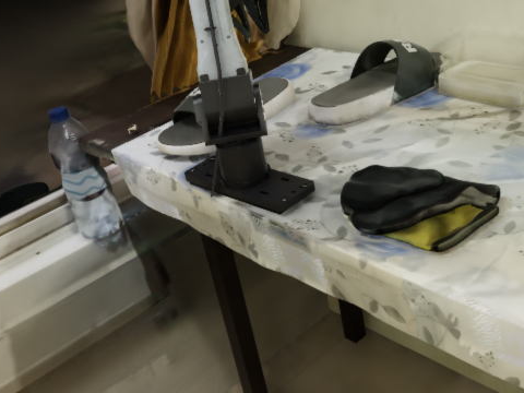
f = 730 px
0.03m of clearance, enough for the clear water bottle located at 95,189? Reply YES or NO.
NO.
I'm curious how long the clear water bottle located at 95,189 is. In metres, please. Reply in plain English.
Around 0.230m, longest side.
Depth of the clear plastic container located at 513,64 from the viewer? In metres, please. Reply in plain English.
1.179m or so.
